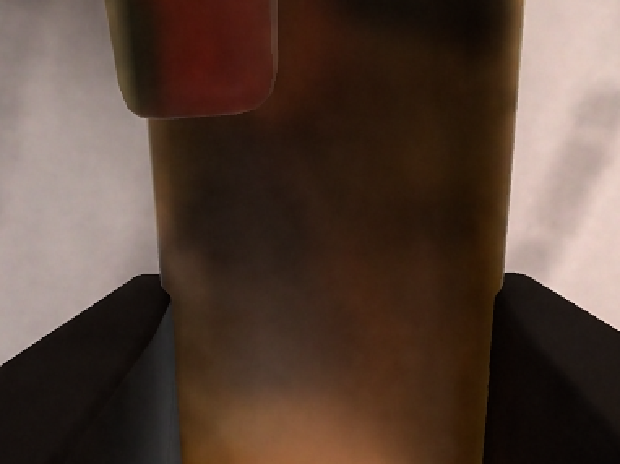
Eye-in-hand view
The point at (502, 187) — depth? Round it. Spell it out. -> Eight centimetres.
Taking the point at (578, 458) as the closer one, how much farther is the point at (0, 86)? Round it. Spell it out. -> Eight centimetres.
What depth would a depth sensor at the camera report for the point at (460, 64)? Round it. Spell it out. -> Eight centimetres.
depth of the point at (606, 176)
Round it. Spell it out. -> Fourteen centimetres.
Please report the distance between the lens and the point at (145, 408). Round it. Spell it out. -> Seven centimetres.
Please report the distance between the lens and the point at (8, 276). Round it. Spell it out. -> Fifteen centimetres.
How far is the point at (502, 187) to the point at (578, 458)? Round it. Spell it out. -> Two centimetres.
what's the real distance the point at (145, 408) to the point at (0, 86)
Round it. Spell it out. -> Seven centimetres.
